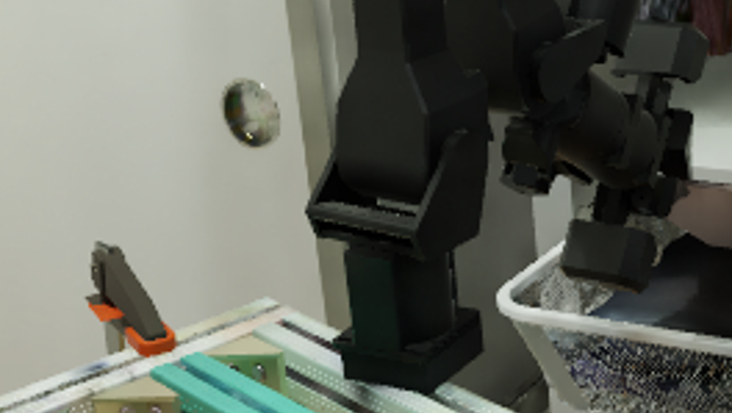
distance camera the point at (95, 4) 142 cm
Is the separation between the point at (201, 206) and the camera under 70 cm? No
Find the depth of the point at (109, 90). 145 cm
From this vantage point, how far off is the point at (73, 225)? 154 cm
Tell me the distance from the viewpoint to the point at (228, 48). 135 cm
Which object lies further away from the lens, the point at (422, 248) or the point at (664, 142)? The point at (664, 142)
